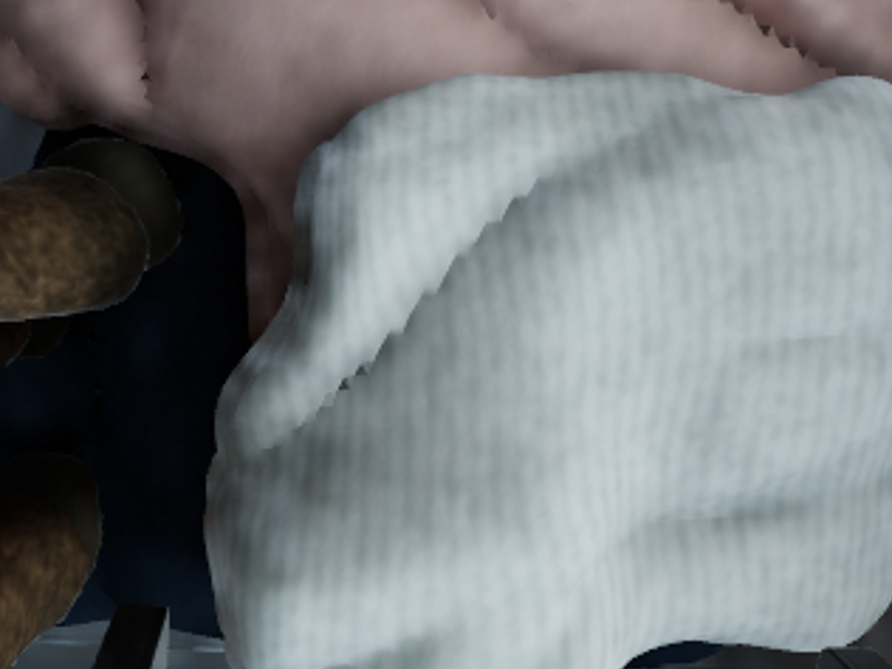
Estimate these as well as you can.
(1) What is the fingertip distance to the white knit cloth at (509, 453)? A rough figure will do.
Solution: Around 0.05 meters.
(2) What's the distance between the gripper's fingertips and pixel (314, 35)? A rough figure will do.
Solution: Around 0.12 meters.
